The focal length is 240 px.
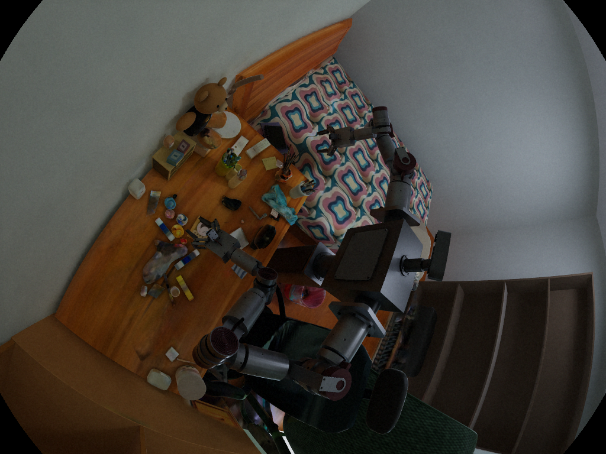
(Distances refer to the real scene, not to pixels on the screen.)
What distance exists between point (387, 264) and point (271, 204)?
59.1 centimetres

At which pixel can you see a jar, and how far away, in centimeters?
(188, 381), 65.7 centimeters

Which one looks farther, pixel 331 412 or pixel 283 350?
pixel 283 350

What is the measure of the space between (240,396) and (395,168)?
1250mm

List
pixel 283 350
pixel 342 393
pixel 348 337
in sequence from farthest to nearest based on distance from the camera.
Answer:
pixel 283 350, pixel 348 337, pixel 342 393

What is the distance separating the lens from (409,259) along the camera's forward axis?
705mm

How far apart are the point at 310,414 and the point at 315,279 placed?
60.4cm

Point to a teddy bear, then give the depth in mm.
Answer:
[215,106], 649 mm

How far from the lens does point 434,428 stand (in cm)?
67.4

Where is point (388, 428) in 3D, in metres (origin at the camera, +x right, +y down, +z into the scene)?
(0.290, 0.685, 0.565)

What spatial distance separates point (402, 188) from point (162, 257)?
0.957 meters

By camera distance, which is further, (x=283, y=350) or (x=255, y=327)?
(x=255, y=327)

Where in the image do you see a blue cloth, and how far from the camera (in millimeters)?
[274, 201], 1076 millimeters

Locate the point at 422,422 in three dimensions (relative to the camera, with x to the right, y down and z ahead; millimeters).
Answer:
(536, 875, 714)

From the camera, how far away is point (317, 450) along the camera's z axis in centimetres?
82.2

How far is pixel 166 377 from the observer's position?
68.0 cm

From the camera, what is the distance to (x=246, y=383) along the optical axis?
108.4 centimetres

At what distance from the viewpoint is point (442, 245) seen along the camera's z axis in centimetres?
58.0

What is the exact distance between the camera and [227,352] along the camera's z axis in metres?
0.456

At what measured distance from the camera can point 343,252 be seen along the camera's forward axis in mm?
895
